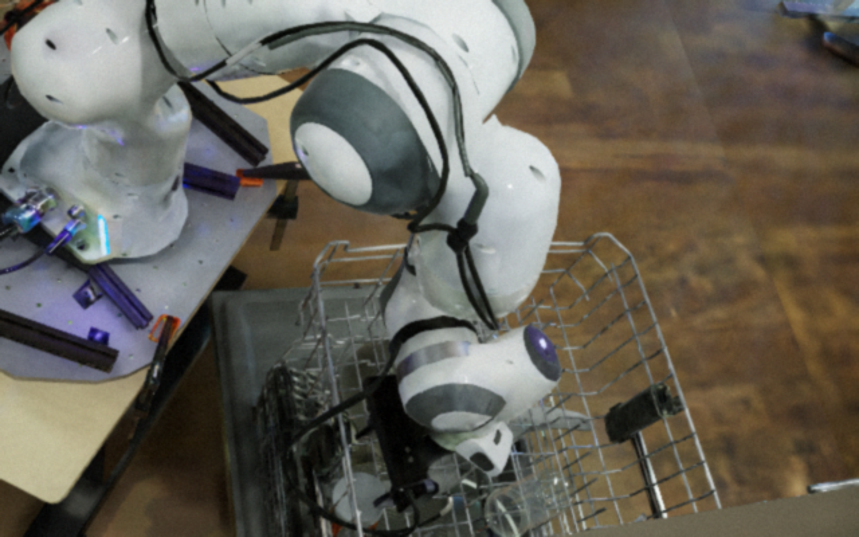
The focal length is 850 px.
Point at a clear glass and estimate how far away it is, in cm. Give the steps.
Pixel: (518, 510)
Endpoints: (517, 480), (539, 524)
Size in pixels = sqrt((539 - 517)**2 + (524 - 480)**2) = 49 px
Actual size ~ 6.4 cm
Depth = focal length * actual size / size in pixels = 850 * 6.4 / 49 = 111.0 cm
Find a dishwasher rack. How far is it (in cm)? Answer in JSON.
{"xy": [644, 410], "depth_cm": 127.9}
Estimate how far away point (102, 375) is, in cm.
100.3
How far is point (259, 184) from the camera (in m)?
1.18
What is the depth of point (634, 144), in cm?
254.3
